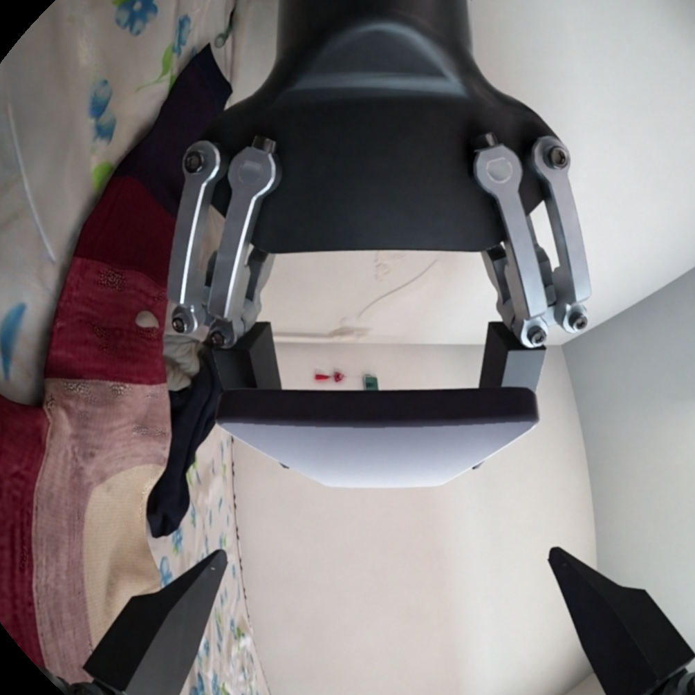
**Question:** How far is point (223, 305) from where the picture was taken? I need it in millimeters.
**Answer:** 76

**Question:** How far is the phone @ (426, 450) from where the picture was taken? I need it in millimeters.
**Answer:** 83

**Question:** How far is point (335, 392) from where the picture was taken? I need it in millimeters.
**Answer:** 66

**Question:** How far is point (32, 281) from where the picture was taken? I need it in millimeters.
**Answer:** 148

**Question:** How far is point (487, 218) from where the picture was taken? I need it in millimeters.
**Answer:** 65

